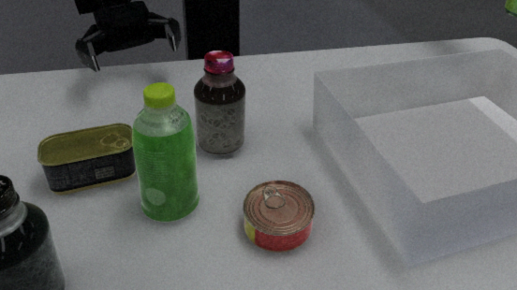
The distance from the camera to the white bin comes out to 0.605 m.
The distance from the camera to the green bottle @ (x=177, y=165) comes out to 0.451 m.
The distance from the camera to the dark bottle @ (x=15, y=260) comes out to 0.338 m.
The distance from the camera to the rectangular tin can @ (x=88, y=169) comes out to 0.506 m.
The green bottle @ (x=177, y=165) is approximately 0.061 m in width.
